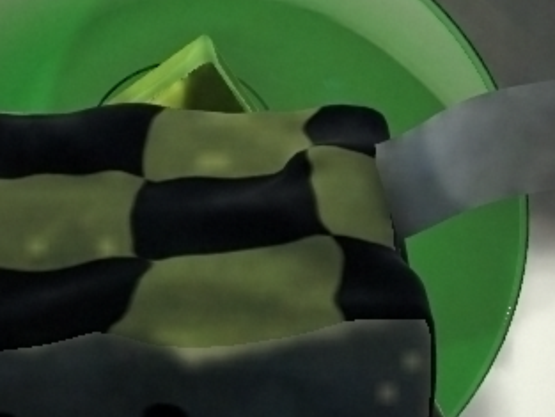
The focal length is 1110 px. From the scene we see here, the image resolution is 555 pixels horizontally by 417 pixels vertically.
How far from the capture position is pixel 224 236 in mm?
155

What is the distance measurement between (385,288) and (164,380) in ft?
0.102

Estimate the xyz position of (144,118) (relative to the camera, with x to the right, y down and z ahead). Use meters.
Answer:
(-0.023, -0.016, 0.191)

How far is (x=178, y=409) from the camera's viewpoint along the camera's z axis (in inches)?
5.43

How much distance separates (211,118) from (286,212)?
0.042 meters

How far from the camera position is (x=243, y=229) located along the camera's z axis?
15.6 centimetres

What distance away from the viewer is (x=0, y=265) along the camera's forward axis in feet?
0.482

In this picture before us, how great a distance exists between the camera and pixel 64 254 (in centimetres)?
15.0

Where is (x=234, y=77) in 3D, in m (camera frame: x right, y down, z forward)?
(-0.012, -0.037, 0.312)

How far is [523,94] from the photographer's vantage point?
0.177m

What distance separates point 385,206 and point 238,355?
0.044 metres

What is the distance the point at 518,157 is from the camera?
0.166 meters

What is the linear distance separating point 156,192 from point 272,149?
25 millimetres

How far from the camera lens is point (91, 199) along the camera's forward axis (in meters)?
0.164

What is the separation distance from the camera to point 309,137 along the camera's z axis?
19.1 cm

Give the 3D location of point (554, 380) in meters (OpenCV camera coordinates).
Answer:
(0.086, 0.054, 0.356)
